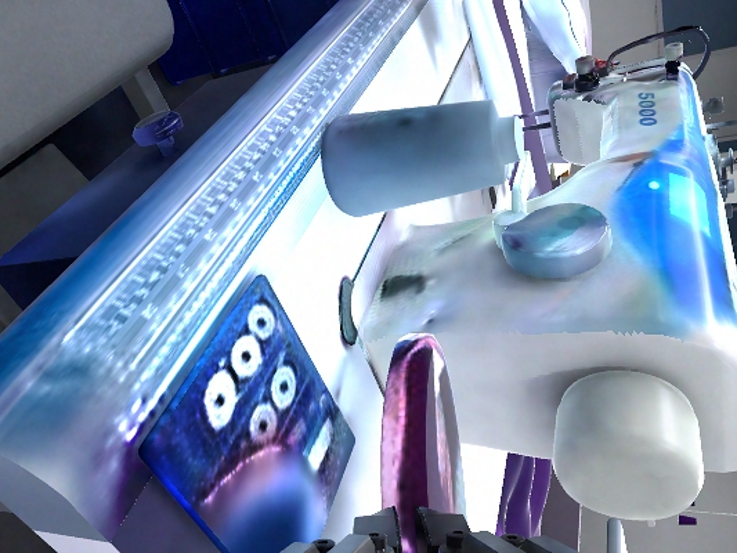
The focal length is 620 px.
1. What is the distance between the camera and the pale thread cone seen at column 367, row 150?
(A) 14 inches (B) 4 inches (C) 8 inches
A
2. From where the camera sits, does the dark blue flat container seen at column 267, row 472 lie nearer than point column 509, row 450?
(A) Yes (B) No
A
3. Judge whether point column 521, row 520 lies more than 50 inches away from the camera.
(A) No (B) Yes
A
4. If I'm looking through this camera, how far away is point column 708, row 201?
(A) 53 inches (B) 29 inches (C) 16 inches (D) 9 inches
C
5. between point column 187, row 473 and point column 219, row 39 which is further from camera
(A) point column 219, row 39 (B) point column 187, row 473
A
6. Point column 620, row 497 is how far from the camera?
(A) 2 inches (B) 3 inches (C) 13 inches (D) 6 inches
C
7. Distance of point column 46, row 25 from the lens?
(A) 11 inches (B) 29 inches (C) 18 inches
B
